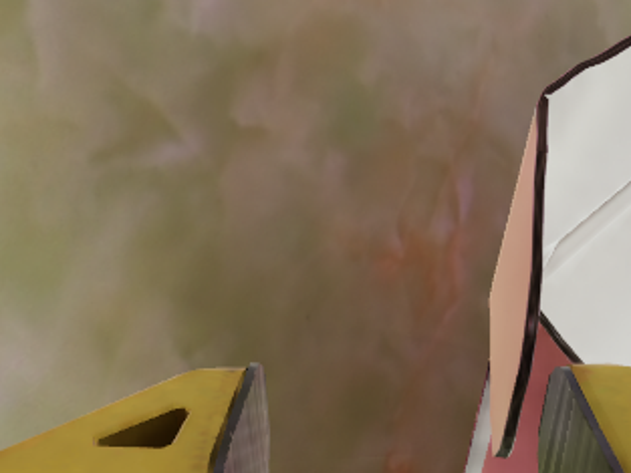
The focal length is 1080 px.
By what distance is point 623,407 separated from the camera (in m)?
0.08

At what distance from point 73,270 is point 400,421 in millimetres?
85

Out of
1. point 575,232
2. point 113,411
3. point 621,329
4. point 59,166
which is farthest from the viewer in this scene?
point 59,166

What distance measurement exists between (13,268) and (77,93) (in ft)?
0.12

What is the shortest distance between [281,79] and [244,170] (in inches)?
0.88

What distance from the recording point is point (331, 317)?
0.774 ft

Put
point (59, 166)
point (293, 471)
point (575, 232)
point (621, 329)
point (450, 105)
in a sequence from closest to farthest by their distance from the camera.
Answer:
1. point (575, 232)
2. point (621, 329)
3. point (59, 166)
4. point (293, 471)
5. point (450, 105)

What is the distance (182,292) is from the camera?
21.5 centimetres

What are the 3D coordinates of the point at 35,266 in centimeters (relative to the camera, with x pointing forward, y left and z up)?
(19.8, 5.1, -0.6)

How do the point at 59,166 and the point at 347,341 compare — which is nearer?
the point at 59,166

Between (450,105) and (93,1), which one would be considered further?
(450,105)

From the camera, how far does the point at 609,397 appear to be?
8.1 cm

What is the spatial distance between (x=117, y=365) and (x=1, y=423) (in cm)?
2.4

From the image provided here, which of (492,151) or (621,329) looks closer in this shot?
(621,329)

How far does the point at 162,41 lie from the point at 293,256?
52mm

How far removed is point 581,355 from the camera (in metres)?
0.15

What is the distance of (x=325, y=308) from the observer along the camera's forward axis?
0.772ft

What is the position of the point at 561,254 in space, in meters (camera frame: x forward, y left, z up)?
(0.117, -0.027, -0.002)

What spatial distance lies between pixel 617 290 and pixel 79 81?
0.11 m

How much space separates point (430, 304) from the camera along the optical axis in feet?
0.83

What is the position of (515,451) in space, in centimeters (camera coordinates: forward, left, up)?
(12.5, -2.3, -2.5)

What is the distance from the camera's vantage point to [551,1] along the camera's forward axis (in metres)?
0.28

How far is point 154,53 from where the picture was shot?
215 millimetres
